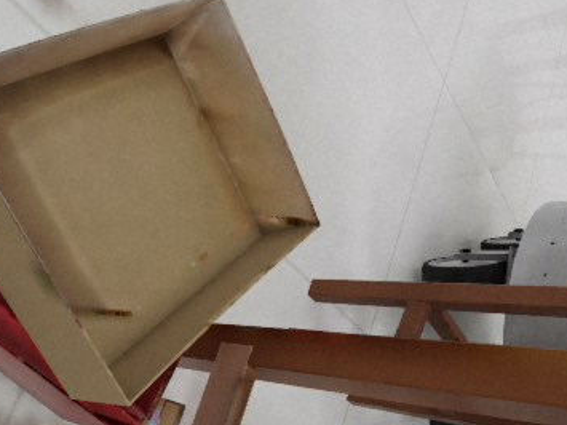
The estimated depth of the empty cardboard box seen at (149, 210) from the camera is 57.6 cm.
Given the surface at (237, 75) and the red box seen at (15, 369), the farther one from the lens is the surface at (237, 75).
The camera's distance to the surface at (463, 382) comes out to 48.7 cm.
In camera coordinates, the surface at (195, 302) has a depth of 57.2 cm.
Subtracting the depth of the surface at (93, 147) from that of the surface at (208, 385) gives 9.7 cm.
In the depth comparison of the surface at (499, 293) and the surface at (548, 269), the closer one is the surface at (499, 293).
